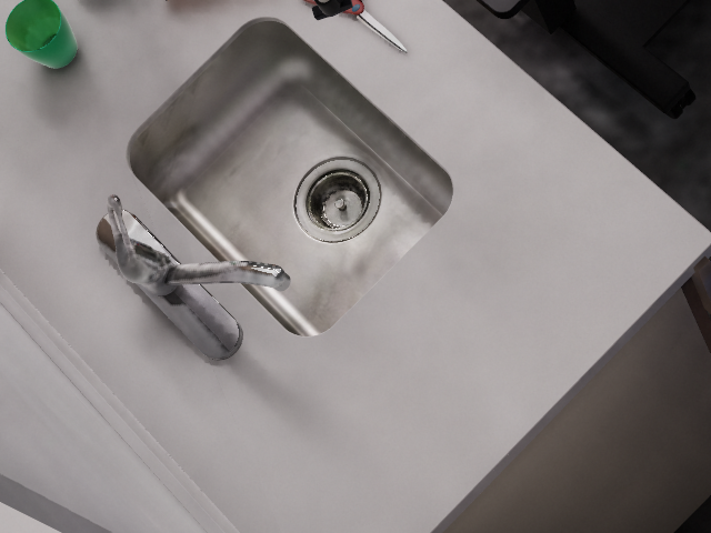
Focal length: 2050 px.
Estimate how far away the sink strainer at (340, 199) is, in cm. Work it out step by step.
Real span ~ 8.0 cm
Endpoints: (310, 215), (365, 188)
Span in the image = sqrt((365 - 310)**2 + (215 - 188)**2) = 61 px
Distance = focal length * real span / span in the image = 2050 * 8.0 / 61 = 268.9 cm
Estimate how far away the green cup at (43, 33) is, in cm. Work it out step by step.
Real span ~ 9.9 cm
Endpoints: (15, 6), (71, 61)
Span in the image = sqrt((71 - 15)**2 + (61 - 6)**2) = 78 px
Distance = focal length * real span / span in the image = 2050 * 9.9 / 78 = 260.2 cm
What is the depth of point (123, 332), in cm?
247.2
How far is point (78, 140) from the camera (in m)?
2.579
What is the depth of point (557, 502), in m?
2.592
